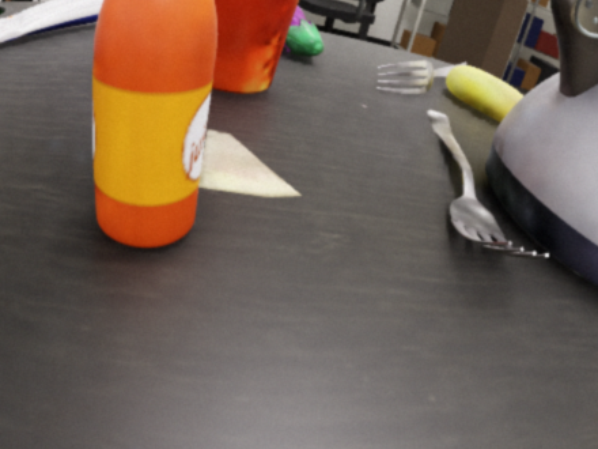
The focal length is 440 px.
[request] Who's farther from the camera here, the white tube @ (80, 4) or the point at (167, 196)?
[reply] the white tube @ (80, 4)
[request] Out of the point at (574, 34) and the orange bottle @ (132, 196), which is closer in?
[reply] the orange bottle @ (132, 196)
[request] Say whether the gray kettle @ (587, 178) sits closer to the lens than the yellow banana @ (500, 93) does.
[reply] yes
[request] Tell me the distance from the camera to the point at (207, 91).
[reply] ~11.0 centimetres
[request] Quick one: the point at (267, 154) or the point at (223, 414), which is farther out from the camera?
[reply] the point at (267, 154)
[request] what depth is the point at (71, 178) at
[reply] ~14.7 centimetres
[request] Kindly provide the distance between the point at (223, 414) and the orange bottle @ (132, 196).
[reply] ~6.2 centimetres
